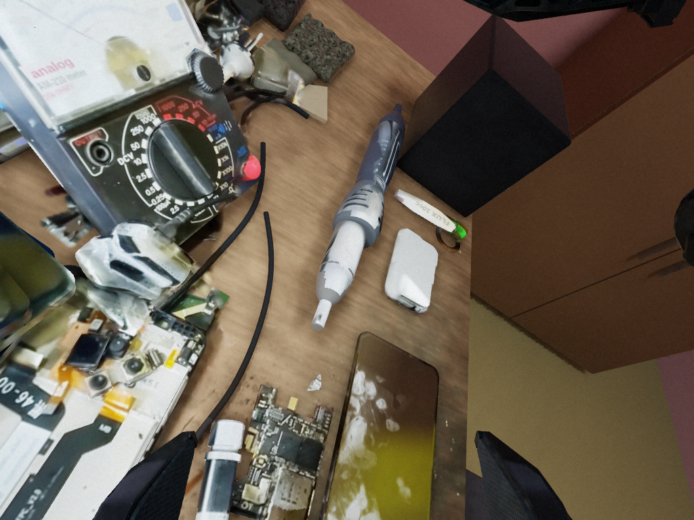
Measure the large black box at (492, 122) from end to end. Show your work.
Real size ≈ 16.6 cm
Edge pixels: (430, 192), (547, 61)
Size in the image = √((547 − 430)² + (192 − 61)²) = 176 px
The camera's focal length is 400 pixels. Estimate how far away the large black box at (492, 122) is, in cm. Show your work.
Distance = focal length × real size ÷ size in the image = 400 × 16.6 ÷ 176 = 37.7 cm
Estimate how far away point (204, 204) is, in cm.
22.4
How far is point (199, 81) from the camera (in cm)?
21.7
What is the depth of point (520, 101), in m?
0.312
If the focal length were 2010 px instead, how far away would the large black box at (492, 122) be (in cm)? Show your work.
Distance = focal length × real size ÷ size in the image = 2010 × 16.6 ÷ 176 = 189.6 cm
